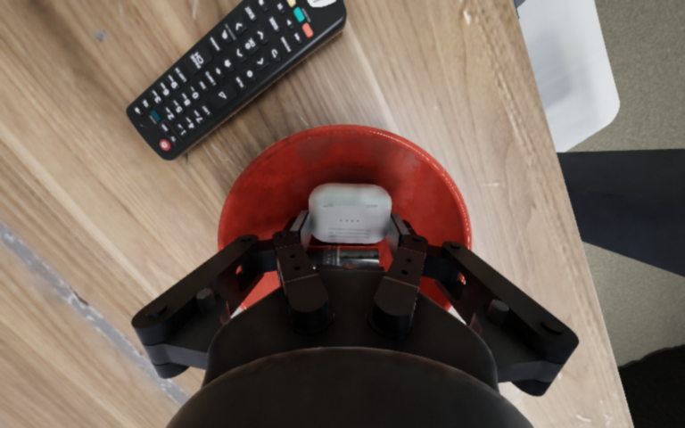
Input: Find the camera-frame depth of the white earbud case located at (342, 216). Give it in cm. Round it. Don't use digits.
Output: Fourteen centimetres.
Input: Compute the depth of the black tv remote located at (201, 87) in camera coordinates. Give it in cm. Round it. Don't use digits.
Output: Fourteen centimetres.
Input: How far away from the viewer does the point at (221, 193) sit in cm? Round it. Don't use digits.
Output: Eighteen centimetres.
